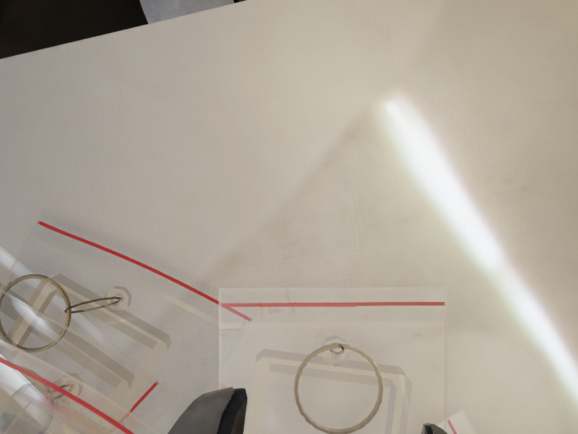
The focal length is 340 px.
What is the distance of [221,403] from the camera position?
80 millimetres

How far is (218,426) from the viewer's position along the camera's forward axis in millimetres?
74

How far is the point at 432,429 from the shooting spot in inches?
3.86

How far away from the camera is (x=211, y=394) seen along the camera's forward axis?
0.084m

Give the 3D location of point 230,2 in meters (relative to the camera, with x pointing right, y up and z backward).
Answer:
(-0.086, 0.314, -0.471)

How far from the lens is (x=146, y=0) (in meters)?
0.491

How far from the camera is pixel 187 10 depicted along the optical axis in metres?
0.478

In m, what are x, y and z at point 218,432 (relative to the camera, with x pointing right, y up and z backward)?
(-0.014, -0.043, -0.073)

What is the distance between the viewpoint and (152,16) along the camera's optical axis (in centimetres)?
49.4

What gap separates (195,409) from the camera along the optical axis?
0.078 metres

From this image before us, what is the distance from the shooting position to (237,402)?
0.081m
